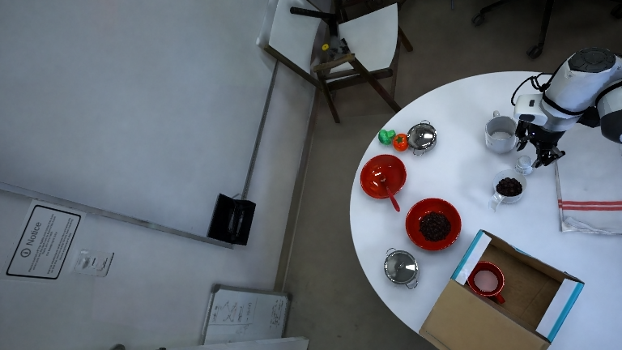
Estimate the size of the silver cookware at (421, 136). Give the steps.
Real span ≈ 9.8 cm
Edges: (406, 136), (436, 136)
Span in pixels = 436 − 406 = 30 px
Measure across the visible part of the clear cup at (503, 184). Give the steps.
Real span ≈ 9.5 cm
Edges: (498, 173), (512, 202)
Span in pixels = √((512 − 498)² + (202 − 173)²) = 32 px
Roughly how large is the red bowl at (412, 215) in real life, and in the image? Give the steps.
Real span ≈ 16.0 cm
Edges: (405, 224), (461, 224)
Span in pixels = 461 − 405 = 56 px
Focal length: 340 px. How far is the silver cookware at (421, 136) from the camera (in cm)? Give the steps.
Depth = focal length × real span ÷ span in pixels = 340 × 9.8 ÷ 30 = 111.1 cm
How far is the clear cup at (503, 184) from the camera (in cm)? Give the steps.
Depth = focal length × real span ÷ span in pixels = 340 × 9.5 ÷ 32 = 100.9 cm
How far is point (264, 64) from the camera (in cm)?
186.7
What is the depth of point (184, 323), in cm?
142.4
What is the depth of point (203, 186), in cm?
149.6
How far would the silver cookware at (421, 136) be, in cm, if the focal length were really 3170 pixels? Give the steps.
Depth = focal length × real span ÷ span in pixels = 3170 × 9.8 ÷ 30 = 1035.5 cm
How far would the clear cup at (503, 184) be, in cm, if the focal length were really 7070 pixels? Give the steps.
Depth = focal length × real span ÷ span in pixels = 7070 × 9.5 ÷ 32 = 2098.9 cm
